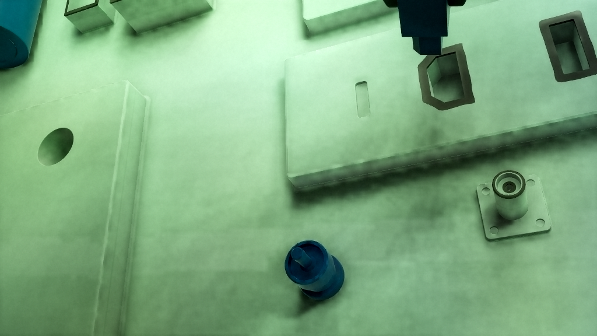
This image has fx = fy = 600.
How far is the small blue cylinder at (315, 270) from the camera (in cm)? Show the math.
Real span: about 1.9 cm
Endpoints: (292, 247), (337, 292)
Span in the image = sqrt((337 - 292)^2 + (292 - 247)^2) = 64 px
Depth = focal length * real span / span in the image = 600 * 1.9 / 64 = 17.8 cm
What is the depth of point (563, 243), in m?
0.162
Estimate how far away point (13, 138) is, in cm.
24.6
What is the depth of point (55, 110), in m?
0.245
